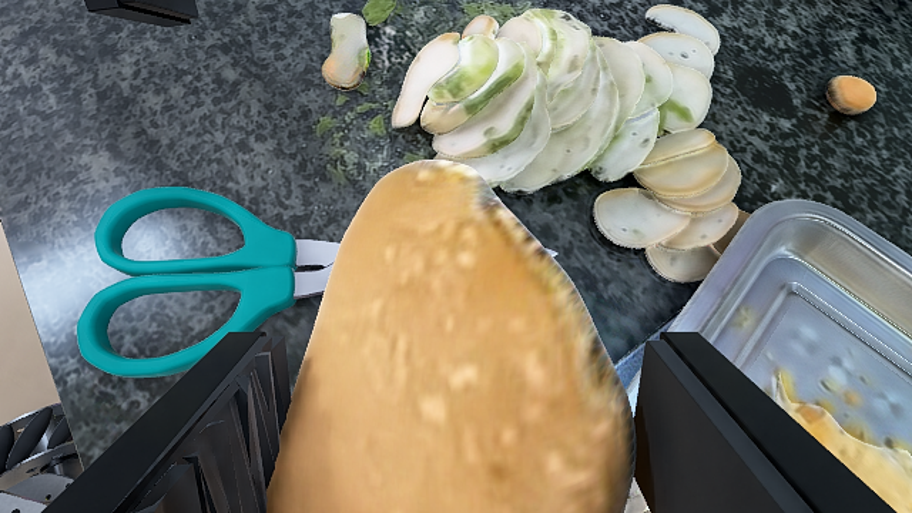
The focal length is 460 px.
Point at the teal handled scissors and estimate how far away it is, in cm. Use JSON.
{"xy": [281, 288], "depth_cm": 21.4}
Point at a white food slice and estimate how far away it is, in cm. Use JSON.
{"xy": [693, 20], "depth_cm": 30.6}
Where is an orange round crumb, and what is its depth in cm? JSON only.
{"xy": [851, 101], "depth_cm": 27.7}
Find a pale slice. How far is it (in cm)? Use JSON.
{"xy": [515, 110], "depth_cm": 23.8}
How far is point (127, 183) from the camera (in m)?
0.245
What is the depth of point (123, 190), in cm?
24.4
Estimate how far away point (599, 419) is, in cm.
6.9
